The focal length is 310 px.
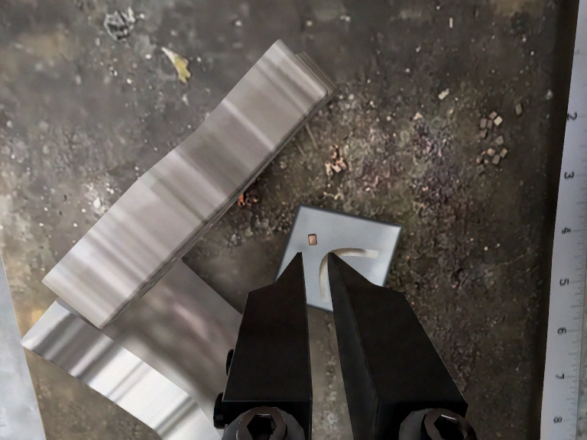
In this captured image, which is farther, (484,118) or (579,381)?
(579,381)

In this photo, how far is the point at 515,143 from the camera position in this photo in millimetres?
112

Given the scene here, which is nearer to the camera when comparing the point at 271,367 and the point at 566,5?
the point at 271,367

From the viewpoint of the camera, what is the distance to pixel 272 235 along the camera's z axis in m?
0.119

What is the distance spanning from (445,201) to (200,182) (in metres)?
0.093

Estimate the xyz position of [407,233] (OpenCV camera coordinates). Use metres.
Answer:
(0.044, 0.005, 0.120)

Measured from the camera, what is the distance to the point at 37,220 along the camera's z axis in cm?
11.7

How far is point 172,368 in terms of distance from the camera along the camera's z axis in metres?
0.080

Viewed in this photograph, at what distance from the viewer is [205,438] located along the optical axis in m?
0.076

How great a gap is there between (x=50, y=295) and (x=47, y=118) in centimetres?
6.7

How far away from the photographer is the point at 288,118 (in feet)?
0.204

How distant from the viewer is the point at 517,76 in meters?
0.108

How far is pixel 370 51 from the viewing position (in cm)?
10.7

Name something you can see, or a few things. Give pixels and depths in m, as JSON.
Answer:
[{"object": "curved hook", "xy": [325, 292], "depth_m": 0.117}]

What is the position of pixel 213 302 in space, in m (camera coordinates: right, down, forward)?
(-0.030, 0.030, 0.116)

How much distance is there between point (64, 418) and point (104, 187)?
10.2 centimetres

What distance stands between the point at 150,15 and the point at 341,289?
0.354ft

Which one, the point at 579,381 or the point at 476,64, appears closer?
the point at 476,64
